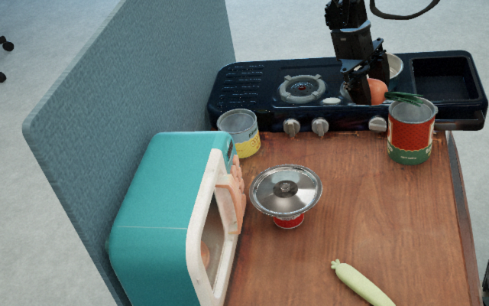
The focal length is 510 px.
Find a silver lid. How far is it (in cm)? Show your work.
Pixel: (287, 197)
Edge pixels: (249, 190), (322, 190)
Size in the image = 322 − 249 = 73 px
True size ≈ 9.9 cm
Depth = focal length × true size / size in the image = 510 × 9.9 / 73 = 69.2 cm
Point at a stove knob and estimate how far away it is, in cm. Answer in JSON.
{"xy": [375, 123], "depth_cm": 82.0}
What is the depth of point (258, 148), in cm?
84.8
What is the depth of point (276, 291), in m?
0.64
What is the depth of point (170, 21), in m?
0.76
